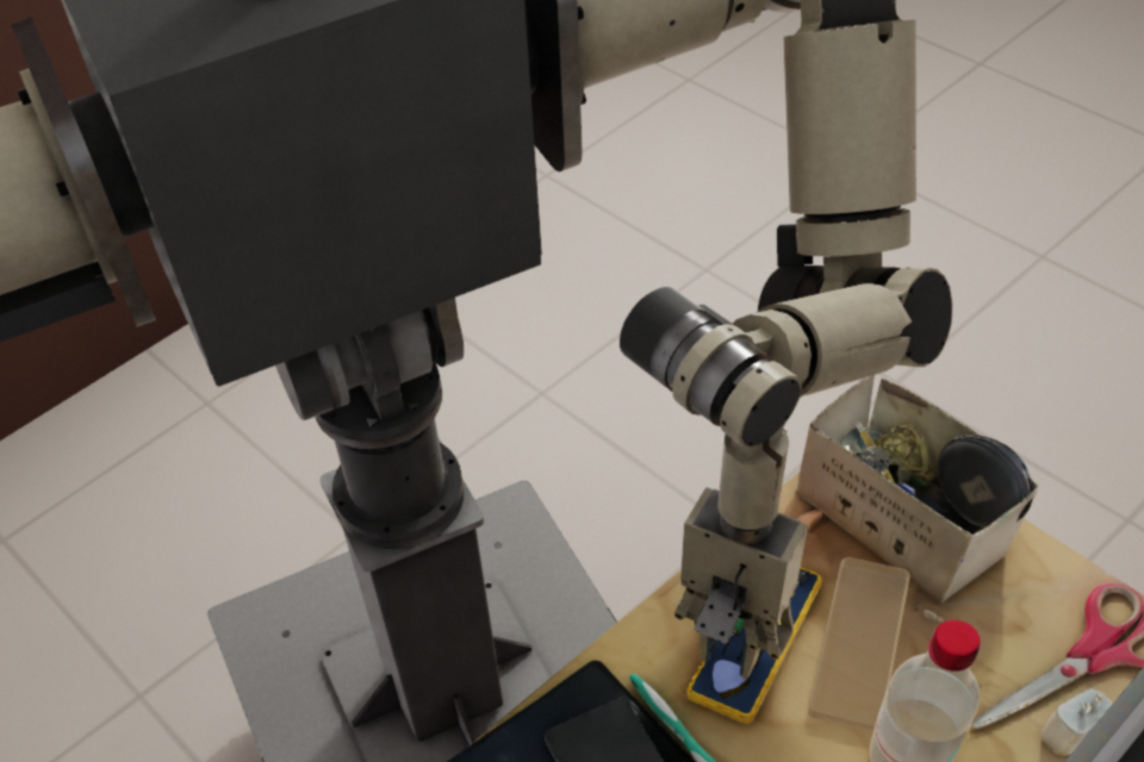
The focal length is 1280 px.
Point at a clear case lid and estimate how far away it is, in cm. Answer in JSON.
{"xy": [858, 699], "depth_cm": 109.9}
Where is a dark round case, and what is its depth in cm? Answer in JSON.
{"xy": [1000, 472], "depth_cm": 110.2}
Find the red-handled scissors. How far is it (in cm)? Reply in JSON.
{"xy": [1092, 637], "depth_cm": 110.4}
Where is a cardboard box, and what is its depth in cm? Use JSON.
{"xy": [882, 530], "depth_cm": 116.3}
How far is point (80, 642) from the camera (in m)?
2.134
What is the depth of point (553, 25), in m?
0.902
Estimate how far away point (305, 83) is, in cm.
84.7
